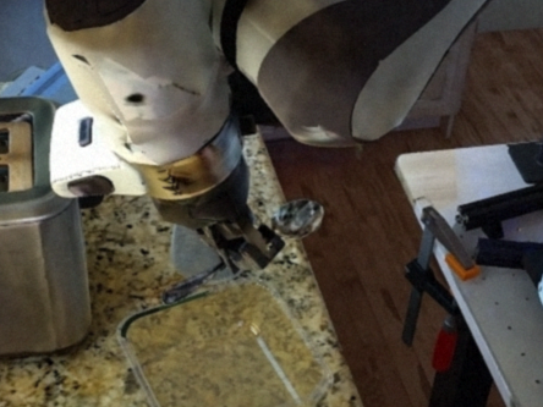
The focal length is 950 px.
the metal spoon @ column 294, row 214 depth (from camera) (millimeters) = 882
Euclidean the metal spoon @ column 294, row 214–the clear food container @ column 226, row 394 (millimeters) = 185
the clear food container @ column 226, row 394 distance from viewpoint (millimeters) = 910
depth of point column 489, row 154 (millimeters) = 1373
